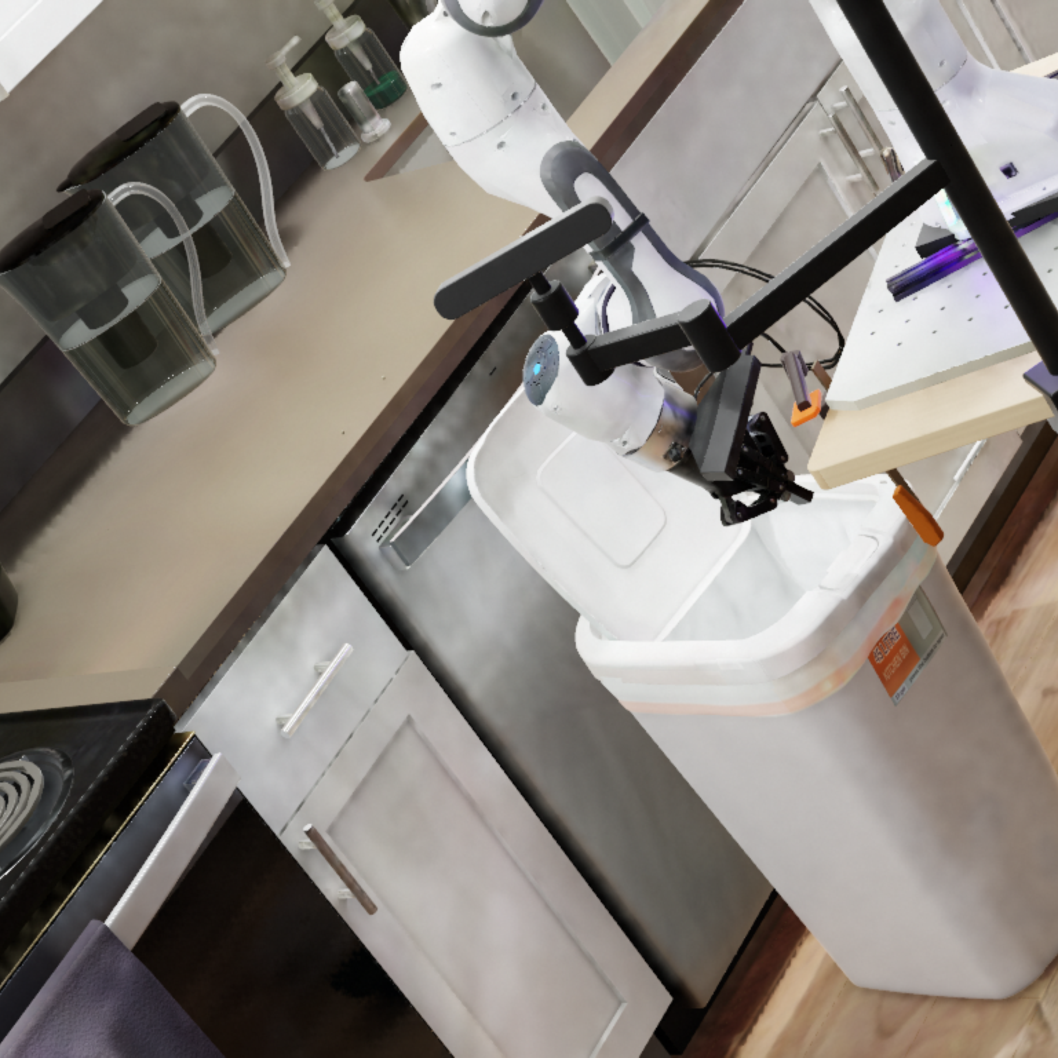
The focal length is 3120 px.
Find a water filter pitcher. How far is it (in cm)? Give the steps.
Pixel: (112, 306)
Edges: (47, 212), (210, 375)
Apparent size = √((210 − 47)² + (375 − 212)²) = 231 px
True size ≈ 27.5 cm
Depth = focal length × true size ÷ apparent size = 3120 × 27.5 ÷ 231 = 371.4 cm
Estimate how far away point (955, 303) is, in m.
3.064
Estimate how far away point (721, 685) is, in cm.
335.6
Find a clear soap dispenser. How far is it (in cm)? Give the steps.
Pixel: (325, 116)
Edges: (277, 51), (342, 163)
Apparent size = √((342 − 277)² + (163 − 51)²) = 129 px
True size ≈ 17.1 cm
Depth = focal length × true size ÷ apparent size = 3120 × 17.1 ÷ 129 = 413.6 cm
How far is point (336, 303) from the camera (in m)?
3.774
